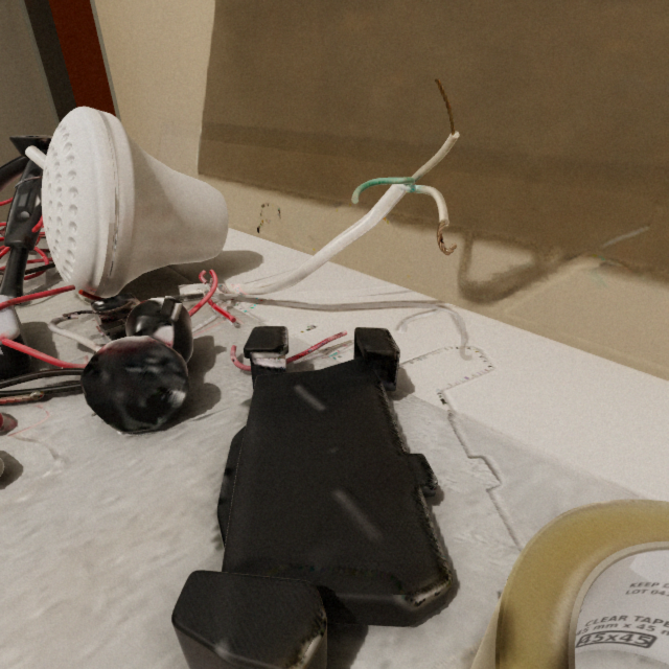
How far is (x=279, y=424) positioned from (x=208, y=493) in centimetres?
3.7

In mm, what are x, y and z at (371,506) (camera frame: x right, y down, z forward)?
(12, 55, 125)

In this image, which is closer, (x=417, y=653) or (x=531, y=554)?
(x=531, y=554)

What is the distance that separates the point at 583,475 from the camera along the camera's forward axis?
0.163 meters

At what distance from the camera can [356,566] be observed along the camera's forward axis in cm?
10.9

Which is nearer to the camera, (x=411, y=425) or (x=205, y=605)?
(x=205, y=605)

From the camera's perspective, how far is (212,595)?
9.0 centimetres

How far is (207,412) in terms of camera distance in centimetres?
19.2

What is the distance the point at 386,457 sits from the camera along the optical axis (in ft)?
0.471

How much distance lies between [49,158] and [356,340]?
0.242 meters

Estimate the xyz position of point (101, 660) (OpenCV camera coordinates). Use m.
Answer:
(-0.062, 0.087, 0.105)

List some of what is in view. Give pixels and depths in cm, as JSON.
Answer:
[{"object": "black rounded gadget", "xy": [152, 360], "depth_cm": 17.1}, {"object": "black phone clamp", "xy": [354, 556], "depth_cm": 11.1}]

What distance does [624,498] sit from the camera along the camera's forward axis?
15.2 centimetres

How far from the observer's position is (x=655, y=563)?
88 mm

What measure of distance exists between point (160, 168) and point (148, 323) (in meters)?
0.148

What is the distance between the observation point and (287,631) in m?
0.084

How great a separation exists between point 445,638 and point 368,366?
0.361 ft

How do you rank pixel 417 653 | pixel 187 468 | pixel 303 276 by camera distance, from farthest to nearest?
1. pixel 303 276
2. pixel 187 468
3. pixel 417 653
